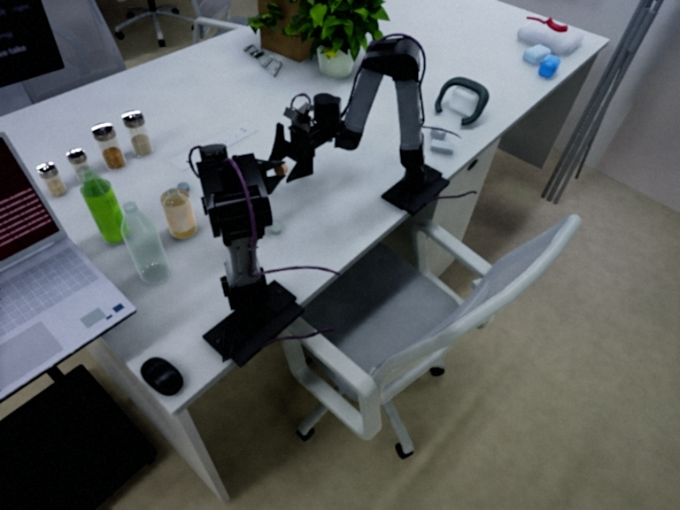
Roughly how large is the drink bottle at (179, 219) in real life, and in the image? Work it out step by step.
Real size: about 13.4 cm
Endpoints: (172, 187), (184, 238)
Size in the image = sqrt((184 - 172)^2 + (238 - 187)^2) = 52 px
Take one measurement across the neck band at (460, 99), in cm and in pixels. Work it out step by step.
Real size: about 16.7 cm
Endpoints: (441, 89), (483, 111)
Size in the image = sqrt((483 - 441)^2 + (111 - 89)^2) = 47 px
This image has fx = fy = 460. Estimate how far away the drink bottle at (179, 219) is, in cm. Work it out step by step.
Distance = focal length * real size / size in the image = 460 * 13.4 / 52 = 118.5 cm
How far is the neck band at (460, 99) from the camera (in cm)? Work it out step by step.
Distance = focal length * real size / size in the image = 460 * 16.7 / 47 = 163.4 cm
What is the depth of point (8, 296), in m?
0.869
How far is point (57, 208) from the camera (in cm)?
120.1
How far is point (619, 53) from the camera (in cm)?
190.0
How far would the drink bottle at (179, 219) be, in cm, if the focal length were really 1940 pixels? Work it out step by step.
Distance = focal length * real size / size in the image = 1940 * 13.4 / 52 = 499.9 cm
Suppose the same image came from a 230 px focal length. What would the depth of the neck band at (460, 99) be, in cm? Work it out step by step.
Distance = focal length * real size / size in the image = 230 * 16.7 / 47 = 81.7 cm
